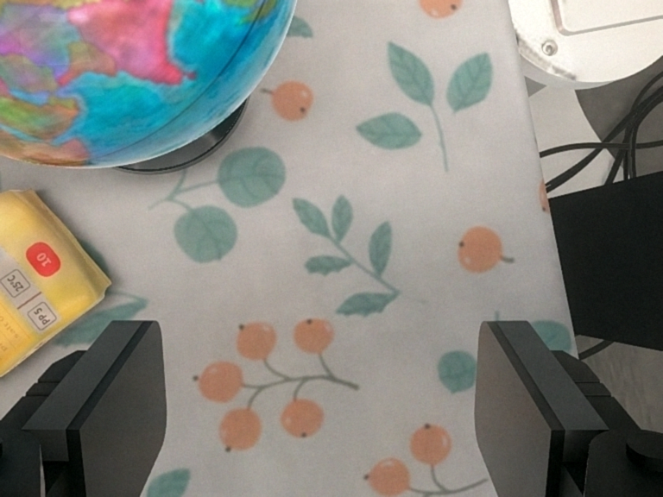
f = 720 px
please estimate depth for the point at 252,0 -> 0.193m, roughly.
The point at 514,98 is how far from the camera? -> Somewhere near 0.389m.
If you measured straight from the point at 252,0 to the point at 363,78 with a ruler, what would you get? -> 0.192m or so.
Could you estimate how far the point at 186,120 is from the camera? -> About 0.208m.
